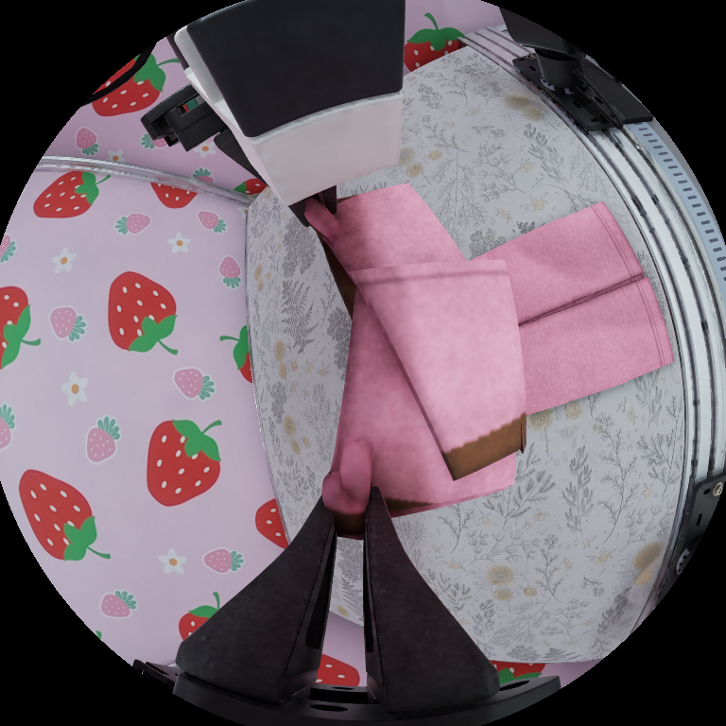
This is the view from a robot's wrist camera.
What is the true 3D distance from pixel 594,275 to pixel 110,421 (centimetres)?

74.5 centimetres

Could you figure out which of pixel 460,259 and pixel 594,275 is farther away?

pixel 594,275

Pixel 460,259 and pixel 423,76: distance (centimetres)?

50.7 centimetres

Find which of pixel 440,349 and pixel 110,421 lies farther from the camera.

pixel 110,421

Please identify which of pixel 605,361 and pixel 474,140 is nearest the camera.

pixel 605,361

